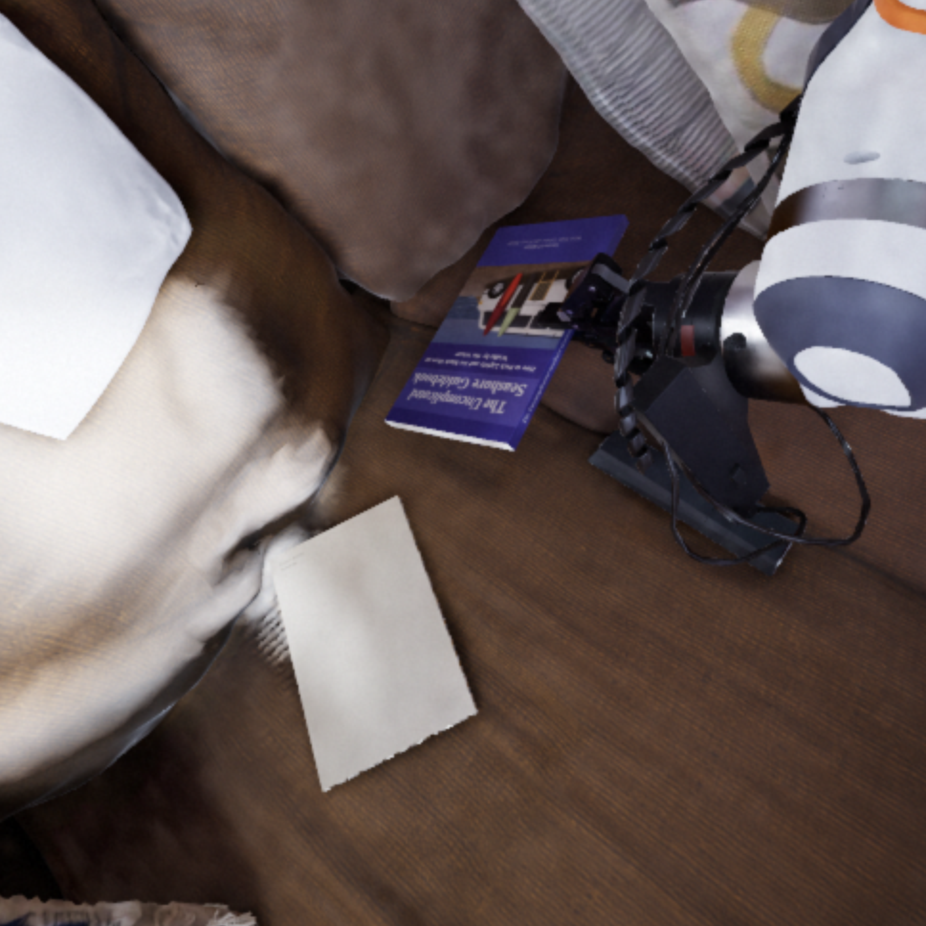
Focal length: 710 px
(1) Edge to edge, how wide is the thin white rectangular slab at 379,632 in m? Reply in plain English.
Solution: About 0.124 m across.
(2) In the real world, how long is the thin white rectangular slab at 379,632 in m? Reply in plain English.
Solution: It comes to about 0.185 m.
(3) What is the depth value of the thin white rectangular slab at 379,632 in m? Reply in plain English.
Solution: Roughly 0.556 m from the viewpoint.
